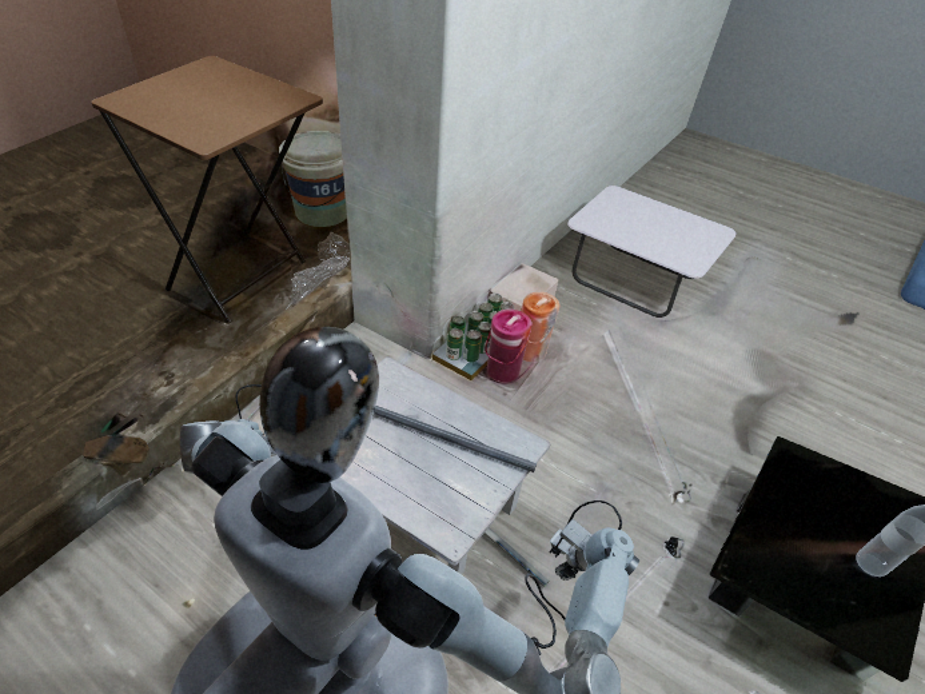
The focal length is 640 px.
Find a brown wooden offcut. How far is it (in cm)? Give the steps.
Location: (118, 449)
Opposite edges: (84, 447), (149, 450)
Size in pixels = √((149 − 84)² + (450 − 447)²) = 65 px
True size ≈ 19.3 cm
Depth = focal length × true size ÷ size in pixels = 640 × 19.3 ÷ 65 = 190.0 cm
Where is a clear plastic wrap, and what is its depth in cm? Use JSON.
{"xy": [335, 254], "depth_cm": 257.6}
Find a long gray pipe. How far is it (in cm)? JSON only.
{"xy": [415, 425], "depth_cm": 180.2}
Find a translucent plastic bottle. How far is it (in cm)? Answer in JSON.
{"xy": [892, 554], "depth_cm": 152.2}
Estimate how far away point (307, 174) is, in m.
2.593
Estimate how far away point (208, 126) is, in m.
2.022
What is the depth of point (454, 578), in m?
0.947
